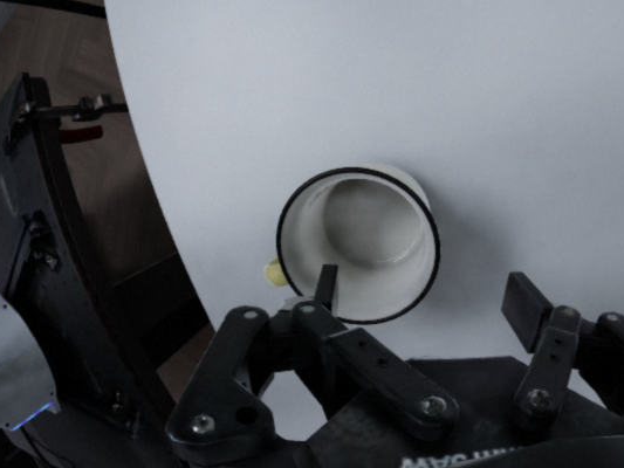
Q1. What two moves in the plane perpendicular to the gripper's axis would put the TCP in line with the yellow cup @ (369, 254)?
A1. 2.4 cm to the left and 3.2 cm down

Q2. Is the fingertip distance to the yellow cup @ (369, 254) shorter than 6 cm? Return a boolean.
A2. false

